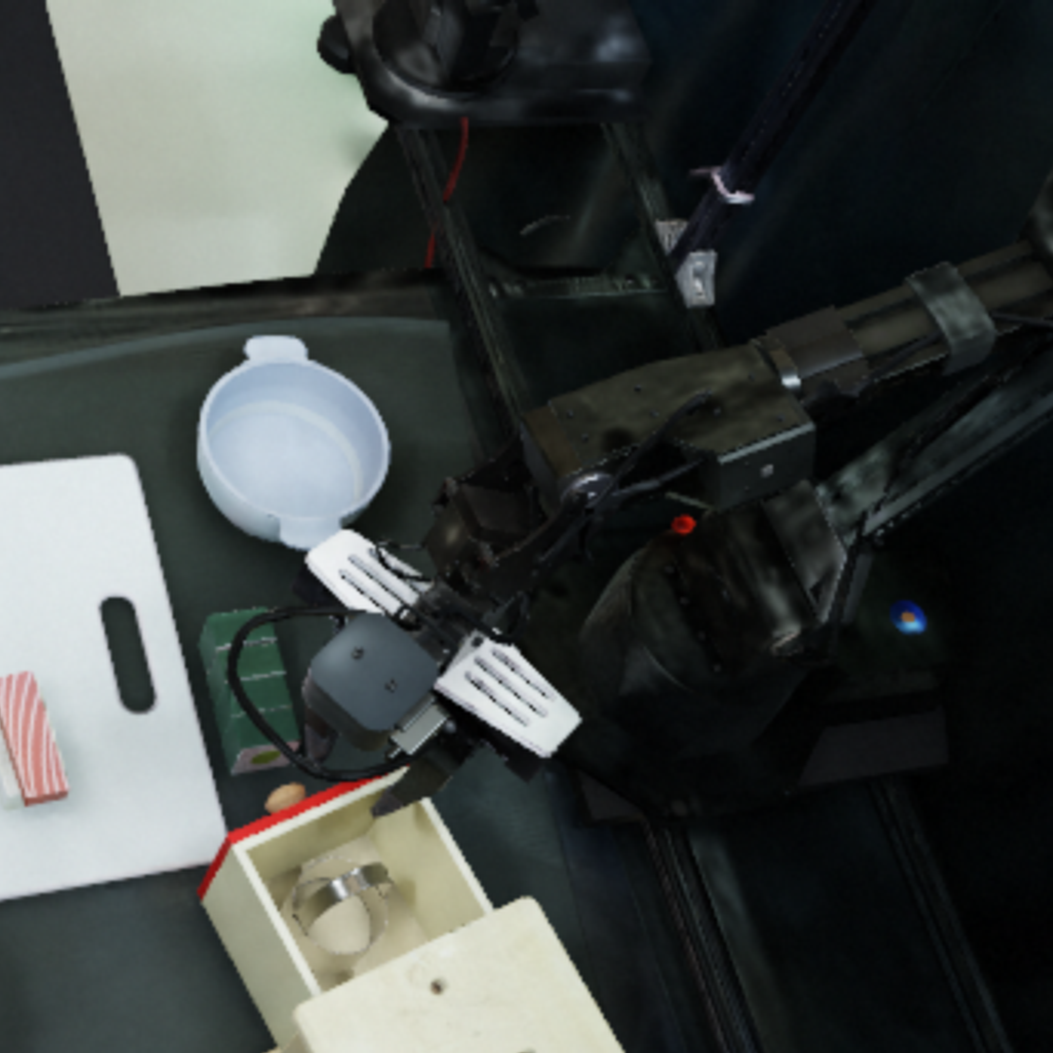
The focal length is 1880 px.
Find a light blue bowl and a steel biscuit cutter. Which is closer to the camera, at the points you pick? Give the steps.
Light blue bowl: pixel (275, 420), depth ~ 123.3 cm
Steel biscuit cutter: pixel (374, 897), depth ~ 106.0 cm
Depths: 106.0 < 123.3
Answer: steel biscuit cutter
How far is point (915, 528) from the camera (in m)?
1.24
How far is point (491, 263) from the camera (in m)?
1.35
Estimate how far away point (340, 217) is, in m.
2.01
